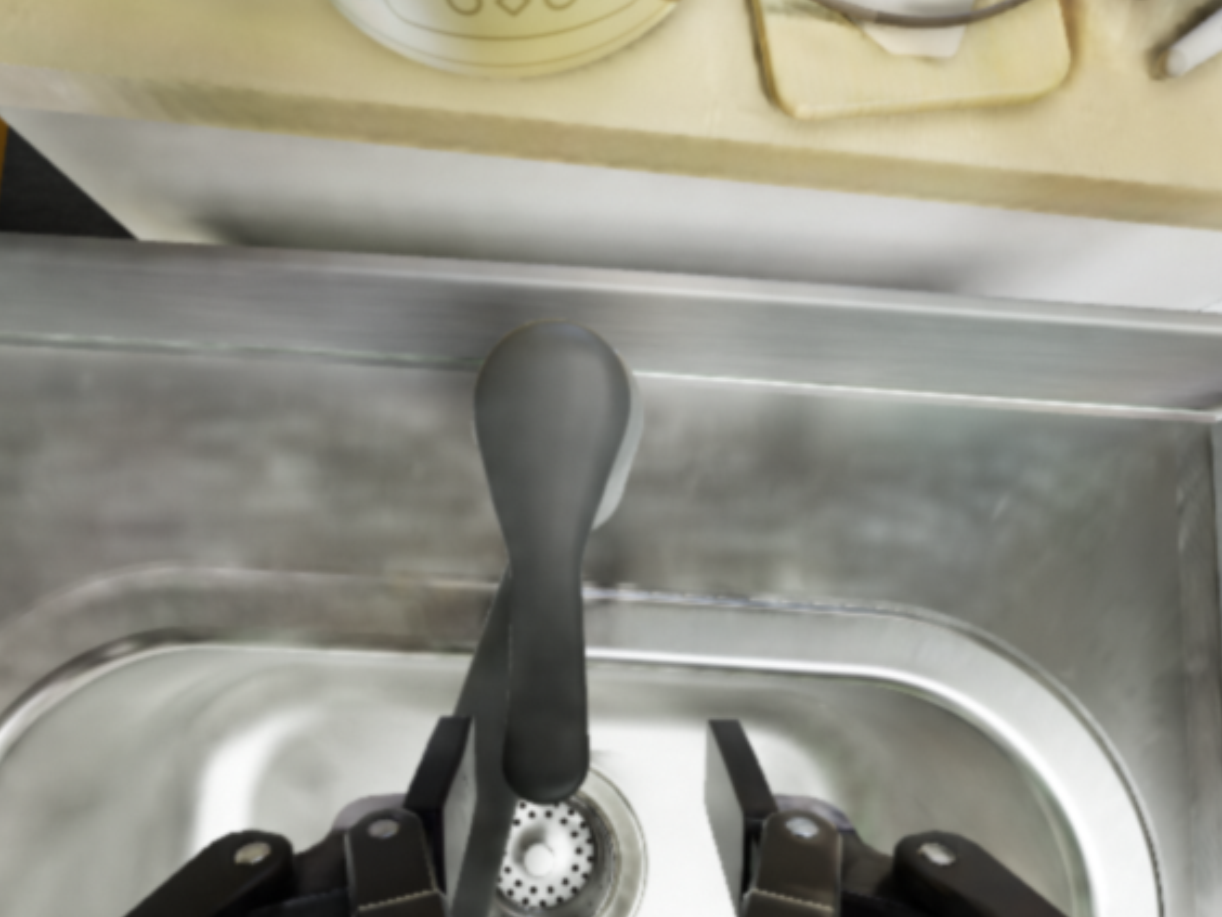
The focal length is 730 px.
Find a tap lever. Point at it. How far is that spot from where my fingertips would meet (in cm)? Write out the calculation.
Where the fingertips would meet: pixel (588, 753), depth ≈ 16.3 cm
Tap lever: pixel (534, 478), depth ≈ 16.7 cm
Forward = object depth - fingertip depth = 16.7 - 16.3 = 0.4 cm
Right of the fingertips ≈ -1.2 cm
Down from the fingertips ≈ -6.2 cm
Total distance = sqrt(forward^2 + right^2 + down^2) = sqrt(0.4^2 + (-1.2)^2 + (-6.2)^2) = 6.3 cm
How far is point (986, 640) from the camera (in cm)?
27.2
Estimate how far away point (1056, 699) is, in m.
0.267
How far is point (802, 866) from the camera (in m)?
0.105
